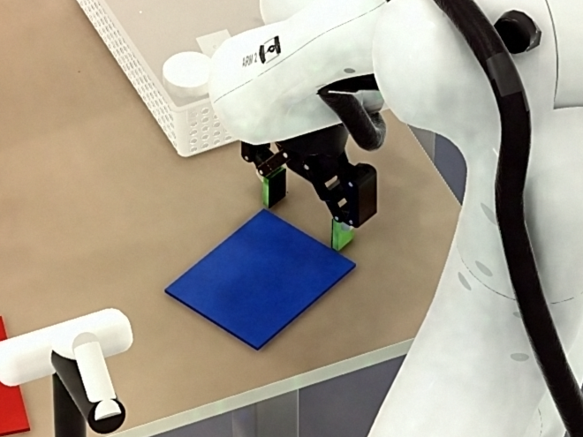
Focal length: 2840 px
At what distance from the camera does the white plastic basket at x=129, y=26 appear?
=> 2.85m
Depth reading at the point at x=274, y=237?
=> 2.64m
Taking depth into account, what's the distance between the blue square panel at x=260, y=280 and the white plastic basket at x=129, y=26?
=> 0.38m
